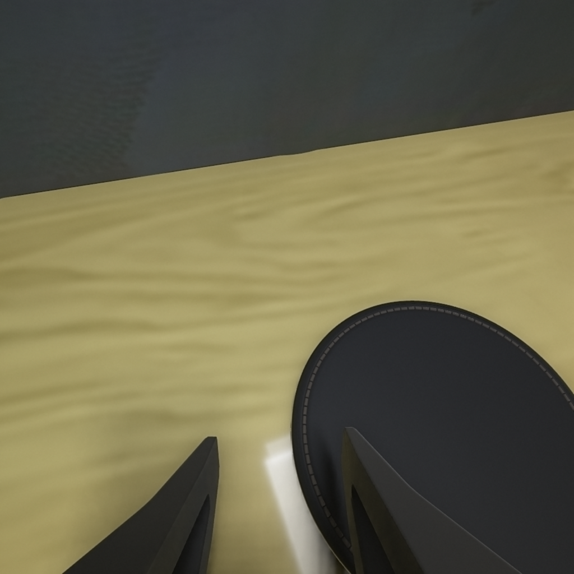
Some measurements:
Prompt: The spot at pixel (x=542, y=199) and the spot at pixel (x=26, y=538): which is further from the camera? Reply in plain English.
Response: Farther: the spot at pixel (x=542, y=199)

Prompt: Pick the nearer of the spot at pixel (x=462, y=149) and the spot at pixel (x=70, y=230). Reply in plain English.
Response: The spot at pixel (x=70, y=230) is closest.

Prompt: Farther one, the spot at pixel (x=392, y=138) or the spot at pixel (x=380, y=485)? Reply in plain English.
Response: The more distant is the spot at pixel (x=392, y=138).

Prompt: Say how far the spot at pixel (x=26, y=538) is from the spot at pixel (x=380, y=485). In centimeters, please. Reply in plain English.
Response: It's about 11.4 centimeters.

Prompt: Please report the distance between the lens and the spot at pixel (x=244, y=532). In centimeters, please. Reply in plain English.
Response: It's about 11.8 centimeters away.

